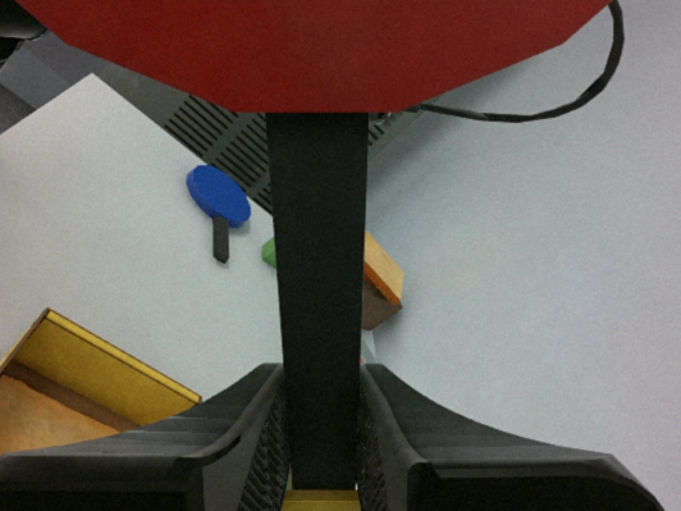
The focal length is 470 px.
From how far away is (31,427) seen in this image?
1.039 feet

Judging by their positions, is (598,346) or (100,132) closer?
(598,346)

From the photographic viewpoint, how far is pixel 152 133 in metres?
0.703

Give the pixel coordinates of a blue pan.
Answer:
(214, 196)

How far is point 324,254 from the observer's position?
7.8 centimetres

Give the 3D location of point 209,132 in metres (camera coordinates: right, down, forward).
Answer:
(-0.296, -0.276, 1.049)

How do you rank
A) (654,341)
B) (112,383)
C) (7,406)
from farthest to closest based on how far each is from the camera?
(654,341) → (112,383) → (7,406)

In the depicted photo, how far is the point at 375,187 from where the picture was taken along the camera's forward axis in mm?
1204

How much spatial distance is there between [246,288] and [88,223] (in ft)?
0.706

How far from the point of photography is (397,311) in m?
0.816

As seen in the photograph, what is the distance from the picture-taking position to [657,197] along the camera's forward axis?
1.951 ft

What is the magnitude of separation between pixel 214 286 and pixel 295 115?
54.7 cm

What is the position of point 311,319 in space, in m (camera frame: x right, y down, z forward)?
(-0.005, 0.012, 0.085)

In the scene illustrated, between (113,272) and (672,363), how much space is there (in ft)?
1.874

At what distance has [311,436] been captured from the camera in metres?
0.100

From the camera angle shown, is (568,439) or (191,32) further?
(568,439)

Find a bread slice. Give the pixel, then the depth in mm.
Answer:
(385, 275), 761 mm

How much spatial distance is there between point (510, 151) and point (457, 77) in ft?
2.909

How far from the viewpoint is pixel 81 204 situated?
503mm
